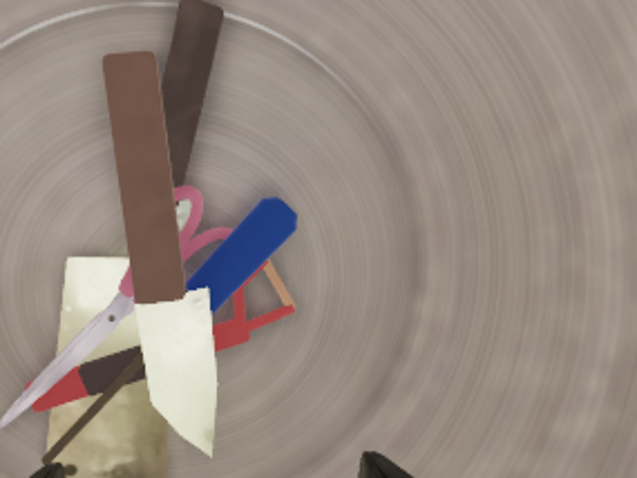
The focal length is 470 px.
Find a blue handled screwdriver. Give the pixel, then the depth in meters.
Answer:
(231, 257), 0.266 meters

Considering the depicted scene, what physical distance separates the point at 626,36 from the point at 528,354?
6.44 inches

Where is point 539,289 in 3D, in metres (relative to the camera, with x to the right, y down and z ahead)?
(0.112, 0.028, 0.264)

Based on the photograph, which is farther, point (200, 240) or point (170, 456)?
point (170, 456)

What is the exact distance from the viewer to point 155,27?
261mm

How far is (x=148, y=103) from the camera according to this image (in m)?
0.236

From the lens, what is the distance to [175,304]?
249mm

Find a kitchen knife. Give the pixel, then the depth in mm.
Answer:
[141,126], 235 mm

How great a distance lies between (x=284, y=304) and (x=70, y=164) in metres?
0.158

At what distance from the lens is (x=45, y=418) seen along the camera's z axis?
278 millimetres

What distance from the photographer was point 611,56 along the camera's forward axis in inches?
6.96

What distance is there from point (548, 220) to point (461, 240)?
0.072m

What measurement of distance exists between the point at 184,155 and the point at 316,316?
0.142 metres

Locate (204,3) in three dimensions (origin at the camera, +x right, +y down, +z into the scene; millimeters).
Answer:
(-63, -126, 252)

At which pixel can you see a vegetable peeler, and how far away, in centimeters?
[68,385], 26.3 centimeters

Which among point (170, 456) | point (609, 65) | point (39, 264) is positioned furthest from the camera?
point (170, 456)

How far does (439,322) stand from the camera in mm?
334

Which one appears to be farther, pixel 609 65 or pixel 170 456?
pixel 170 456

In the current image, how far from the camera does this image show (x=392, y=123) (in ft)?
1.008

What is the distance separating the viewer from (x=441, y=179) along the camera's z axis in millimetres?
310
